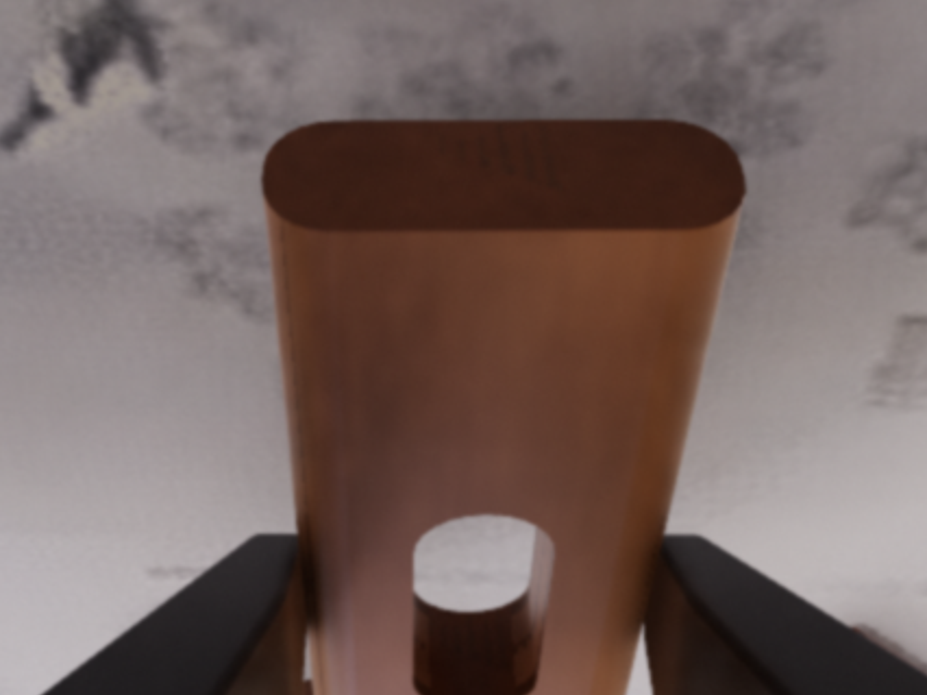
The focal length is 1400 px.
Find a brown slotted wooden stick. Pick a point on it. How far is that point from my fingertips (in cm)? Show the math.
Where the fingertips would meet: at (496, 569), depth ≈ 11.5 cm
Brown slotted wooden stick: at (416, 319), depth ≈ 8.6 cm
Forward = object depth − fingertip depth = 8.6 − 11.5 = -2.9 cm
Right of the fingertips ≈ -0.7 cm
Down from the fingertips ≈ -2.2 cm
Straight-line distance = √(forward² + right² + down²) = √((-2.9)² + (-0.7)² + (-2.2)²) = 3.7 cm
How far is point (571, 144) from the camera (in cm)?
8.5
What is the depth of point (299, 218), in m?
0.081
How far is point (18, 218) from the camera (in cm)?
13.5
